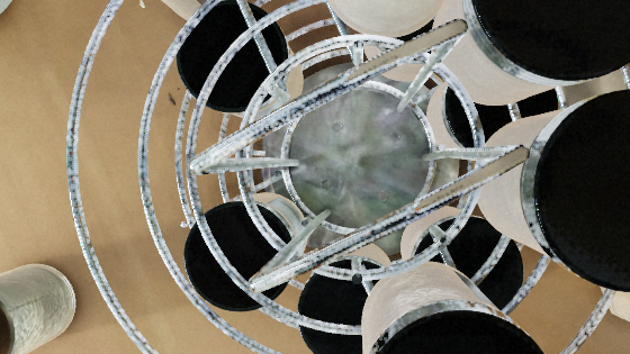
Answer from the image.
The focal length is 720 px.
**Question:** Which is more close to camera, the wire spice rack seen at <352, 191> or the surface at <558, 123>?
**Answer:** The surface at <558, 123>.

**Question:** Compute the depth of the surface at <595, 53> in camera coordinates. Answer in metres.
**Answer:** About 0.153 m.

**Question:** Under 0.2 m from the camera, the surface at <91, 185>?
**Answer:** No.

**Question:** How far does the camera sit from the surface at <592, 228>? Answer in metres.
**Answer:** About 0.154 m.

**Question:** Could you tell me how far apart the surface at <349, 118> and the wire spice rack seen at <352, 191> really are? Answer in metres.
**Answer:** About 0.039 m.

**Question:** Which one is farther, camera-wise: the surface at <539, 102> or the surface at <384, 139>?
**Answer:** The surface at <384, 139>.

